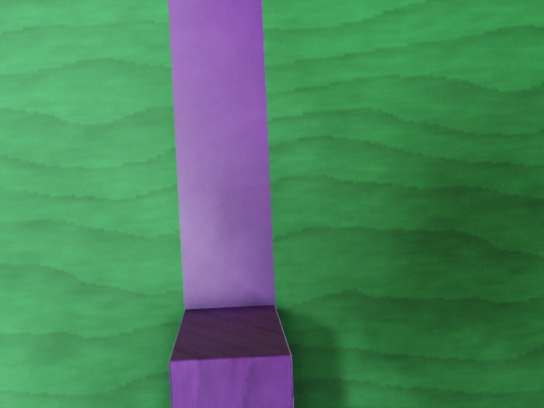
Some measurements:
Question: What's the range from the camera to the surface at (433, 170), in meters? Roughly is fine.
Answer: I'd estimate 0.10 m.

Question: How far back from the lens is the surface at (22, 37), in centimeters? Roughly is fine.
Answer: I'd estimate 9 cm.

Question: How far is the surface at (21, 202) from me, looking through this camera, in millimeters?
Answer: It's roughly 95 mm from the lens.

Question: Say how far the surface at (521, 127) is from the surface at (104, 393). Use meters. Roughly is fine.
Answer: That's roughly 0.08 m.

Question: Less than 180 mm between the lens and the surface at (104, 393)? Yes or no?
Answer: yes

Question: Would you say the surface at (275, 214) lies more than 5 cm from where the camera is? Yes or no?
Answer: yes

